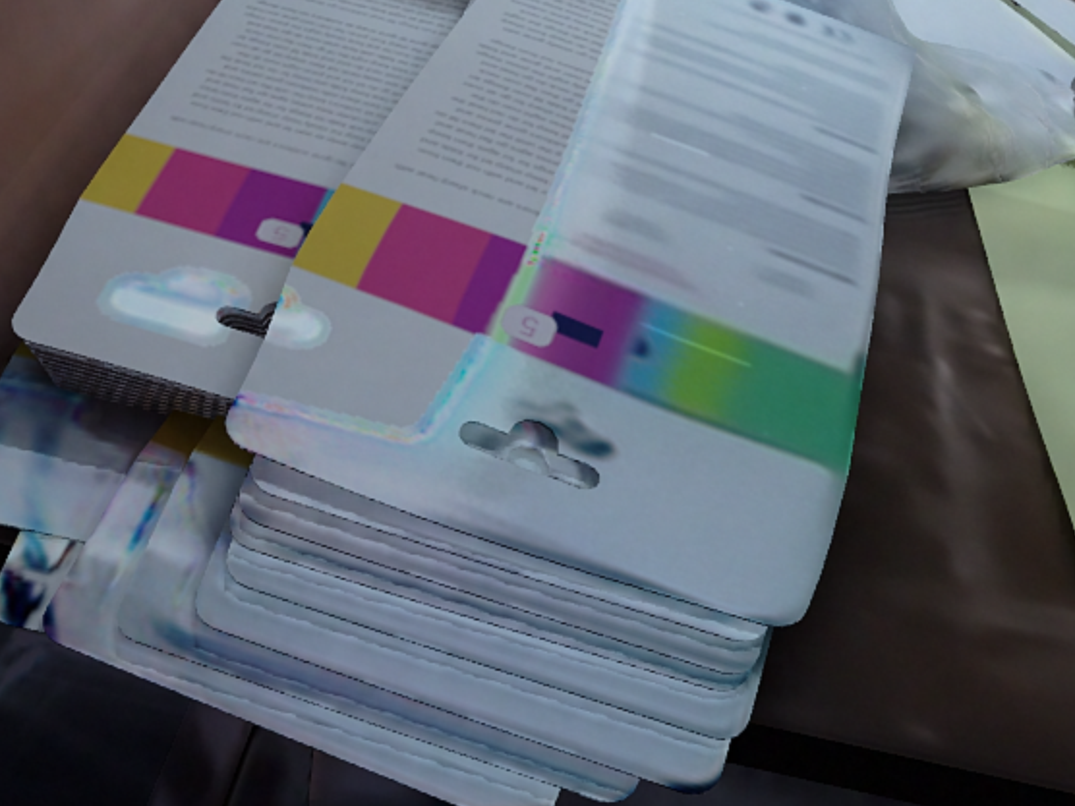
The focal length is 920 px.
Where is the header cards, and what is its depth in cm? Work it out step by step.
Position in the image: (548, 229)
Edge pixels: (348, 173), (867, 348)
Apparent size = √((867 − 348)² + (348 − 173)²) = 548 px
Real size ≈ 14.9 cm
Distance from the camera = focal length × real size ÷ apparent size = 920 × 14.9 ÷ 548 = 25.0 cm
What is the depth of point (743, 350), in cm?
24.1
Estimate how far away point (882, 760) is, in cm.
21.7
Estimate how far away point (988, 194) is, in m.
0.346
